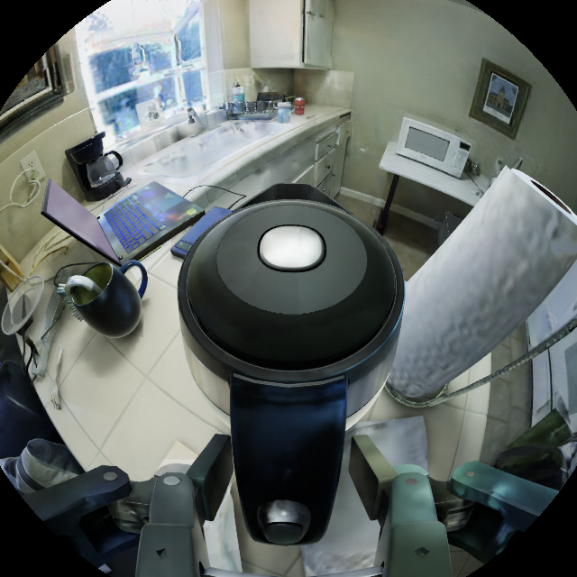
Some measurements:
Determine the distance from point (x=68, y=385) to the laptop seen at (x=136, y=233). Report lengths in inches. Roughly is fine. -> 14 inches
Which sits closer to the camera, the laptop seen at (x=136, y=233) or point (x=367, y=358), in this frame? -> Point (x=367, y=358)
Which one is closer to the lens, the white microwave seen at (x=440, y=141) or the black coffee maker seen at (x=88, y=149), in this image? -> The black coffee maker
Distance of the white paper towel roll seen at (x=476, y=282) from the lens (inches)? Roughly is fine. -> 5 inches
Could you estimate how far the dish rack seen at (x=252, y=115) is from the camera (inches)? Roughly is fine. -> 48 inches
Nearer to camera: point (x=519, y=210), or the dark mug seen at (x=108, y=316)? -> Point (x=519, y=210)
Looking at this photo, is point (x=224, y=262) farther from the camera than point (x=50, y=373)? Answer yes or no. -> No
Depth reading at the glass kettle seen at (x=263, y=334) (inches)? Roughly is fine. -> 3 inches
